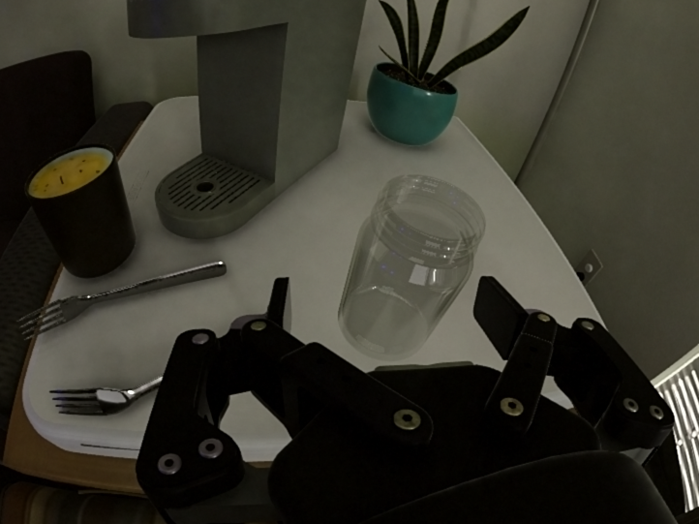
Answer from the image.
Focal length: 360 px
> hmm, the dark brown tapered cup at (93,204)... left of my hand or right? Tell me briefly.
Left!
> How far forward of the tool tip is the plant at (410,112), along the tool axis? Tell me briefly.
Around 36.1 cm to go.
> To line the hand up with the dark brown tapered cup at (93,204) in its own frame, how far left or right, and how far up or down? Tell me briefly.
It's 20.9 cm left and 2.8 cm up.
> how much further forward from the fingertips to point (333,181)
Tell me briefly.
Approx. 28.8 cm.
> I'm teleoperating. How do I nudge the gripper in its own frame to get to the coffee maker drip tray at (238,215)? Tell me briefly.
Shift 10.8 cm left, 1.3 cm down and 18.1 cm forward.
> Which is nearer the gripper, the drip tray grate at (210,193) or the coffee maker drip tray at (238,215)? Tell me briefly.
My pick is the coffee maker drip tray.
